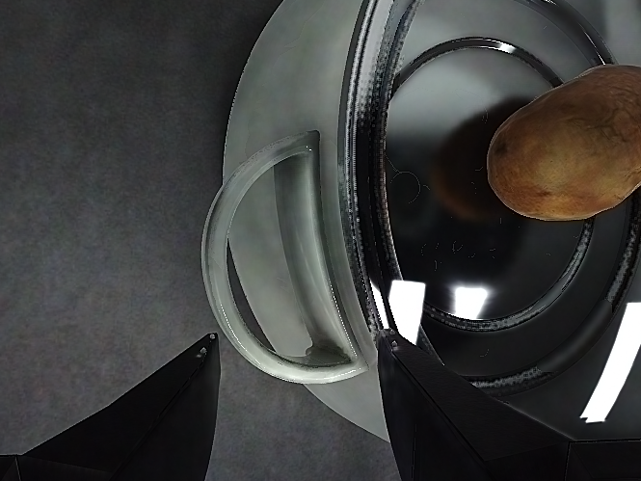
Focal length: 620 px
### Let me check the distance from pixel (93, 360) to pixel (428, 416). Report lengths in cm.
20.3 cm.

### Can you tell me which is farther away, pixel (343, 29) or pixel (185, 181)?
Pixel (185, 181).

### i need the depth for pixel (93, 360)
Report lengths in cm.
26.5 cm.

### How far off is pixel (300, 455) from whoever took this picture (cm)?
30.5 cm.

